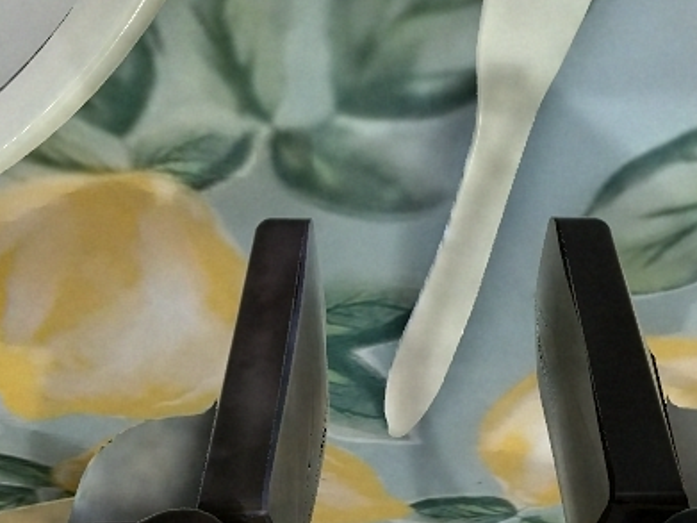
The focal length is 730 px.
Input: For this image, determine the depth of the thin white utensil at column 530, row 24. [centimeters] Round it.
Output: 10 cm
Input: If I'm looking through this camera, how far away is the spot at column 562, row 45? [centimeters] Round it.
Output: 10 cm
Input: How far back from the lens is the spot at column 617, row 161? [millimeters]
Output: 121 mm
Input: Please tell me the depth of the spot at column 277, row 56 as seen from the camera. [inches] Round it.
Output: 4 in
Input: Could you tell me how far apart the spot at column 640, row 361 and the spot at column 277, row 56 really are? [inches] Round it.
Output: 3 in
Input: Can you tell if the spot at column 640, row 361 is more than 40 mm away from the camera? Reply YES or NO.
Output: YES
